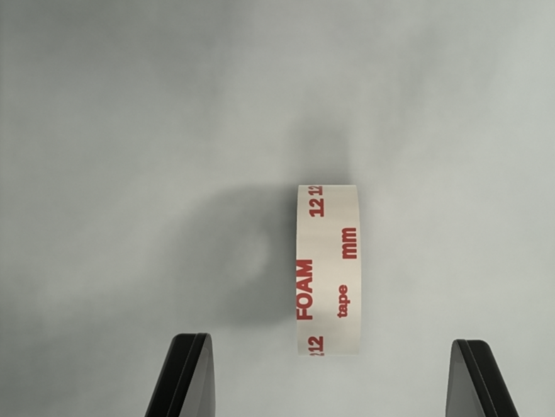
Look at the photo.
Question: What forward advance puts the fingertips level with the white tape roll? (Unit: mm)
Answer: Approximately 30 millimetres.

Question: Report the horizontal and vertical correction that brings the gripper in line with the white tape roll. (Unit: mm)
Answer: Adjust 1 millimetre to the left and 8 millimetres up.

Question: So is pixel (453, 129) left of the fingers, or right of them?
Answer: Right for pixel (453, 129).

